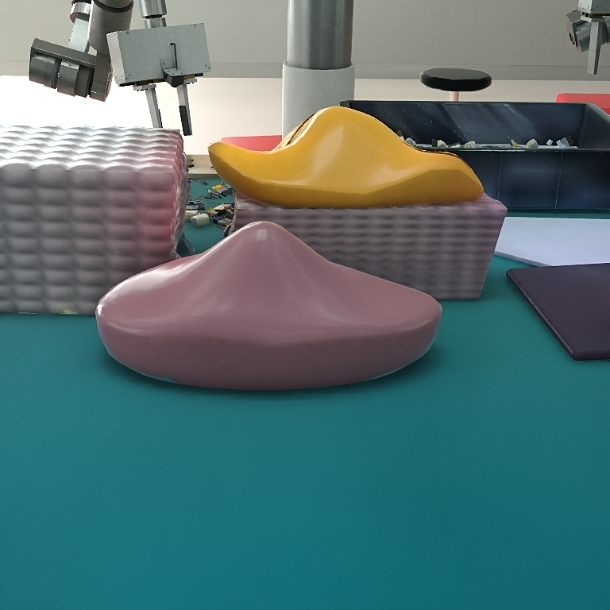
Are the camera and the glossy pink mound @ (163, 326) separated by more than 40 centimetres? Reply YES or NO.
YES
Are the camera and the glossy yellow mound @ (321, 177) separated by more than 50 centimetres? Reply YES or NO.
YES
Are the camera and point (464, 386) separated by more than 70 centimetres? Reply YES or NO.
YES
